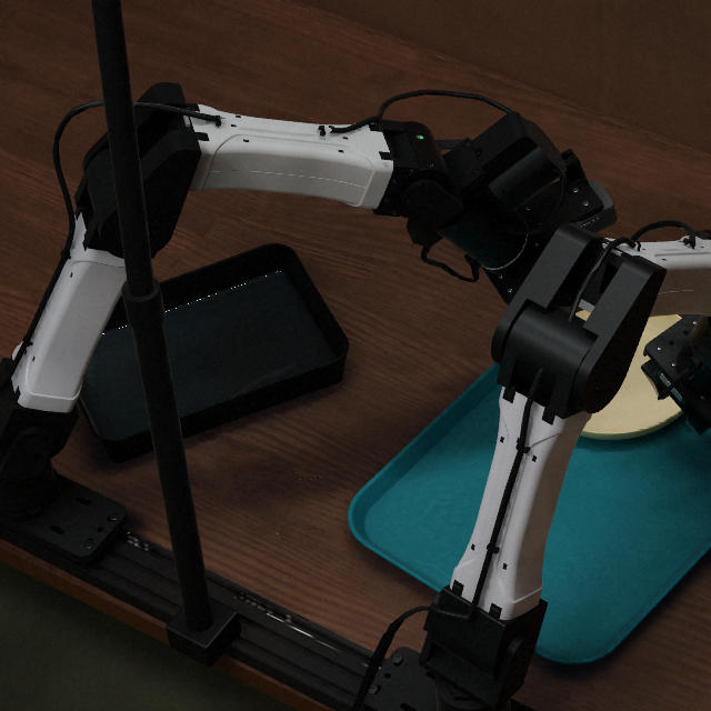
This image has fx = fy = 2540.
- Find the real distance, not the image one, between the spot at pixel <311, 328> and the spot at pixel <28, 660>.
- 0.88 m
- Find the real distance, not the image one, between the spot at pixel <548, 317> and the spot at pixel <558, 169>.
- 0.28 m
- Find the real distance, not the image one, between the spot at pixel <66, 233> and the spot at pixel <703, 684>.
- 0.88 m
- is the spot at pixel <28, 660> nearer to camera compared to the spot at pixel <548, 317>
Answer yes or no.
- no
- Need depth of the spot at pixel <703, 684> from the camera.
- 2.23 m
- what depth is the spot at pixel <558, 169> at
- 2.22 m
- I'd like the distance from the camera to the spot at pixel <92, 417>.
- 2.49 m
